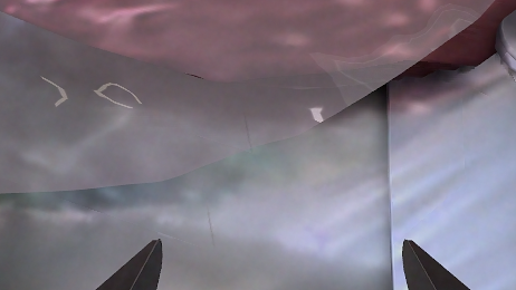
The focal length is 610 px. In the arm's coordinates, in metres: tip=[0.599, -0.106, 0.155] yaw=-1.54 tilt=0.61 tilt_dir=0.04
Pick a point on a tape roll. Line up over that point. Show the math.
Tape roll: at (515, 31)
Where the gripper would land: (281, 261)
Gap right in the picture ≈ 0.105 m
Gap up in the picture ≈ 0.101 m
Picture right, in the arm's axes = (cos(yaw), sin(yaw)) = (cos(-1.54), sin(-1.54)) = (0.031, -1.000)
Picture up, in the arm's axes = (-sin(yaw), cos(yaw)) = (1.000, 0.031)
Move = gap right × picture right + gap up × picture up = 0.105 × (0.031, -1.000) + 0.101 × (1.000, 0.031) = (0.104, -0.102) m
Target = tip + move = (0.599, -0.106) + (0.104, -0.102) = (0.703, -0.208) m
Length of the move = √(0.104² + (-0.102)²) = 0.146 m
Lined up already (within 0.02 m)? 0.146 ≥ 0.02, so no
